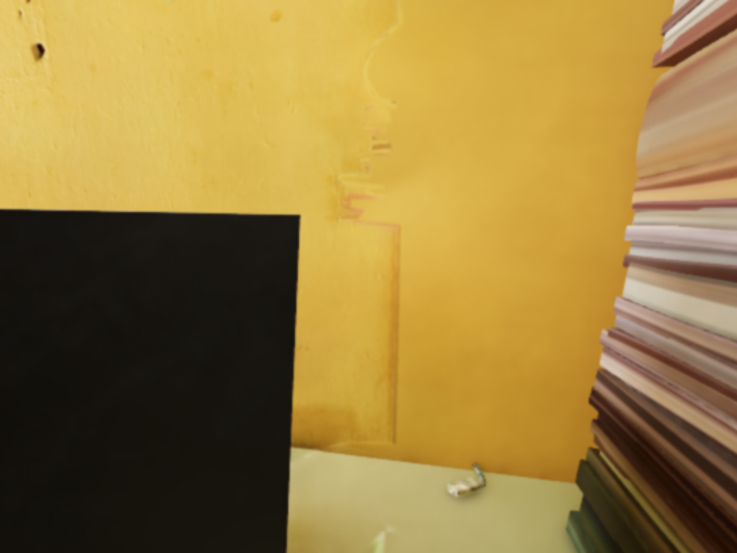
Give an estimate of the distance between the point at (x=220, y=231) and the point at (x=736, y=84). Give it in millimeters. Answer: 383
How do the point at (x=192, y=519) and the point at (x=14, y=362) compare, which is closer to the camera? Answer: point at (x=14, y=362)
Tell me how far into the scene the point at (x=72, y=397) sits, measured from the camera. Give it in millimeters. Answer: 205
Tell me how far it is between the point at (x=11, y=246) and the point at (x=192, y=519). Give it in millimeters. Answer: 204
The point at (x=40, y=447) to the point at (x=72, y=397), how far, in millimeters? Answer: 35
What depth would a depth sensor at the camera report for the point at (x=220, y=231), in millimeters? Answer: 232
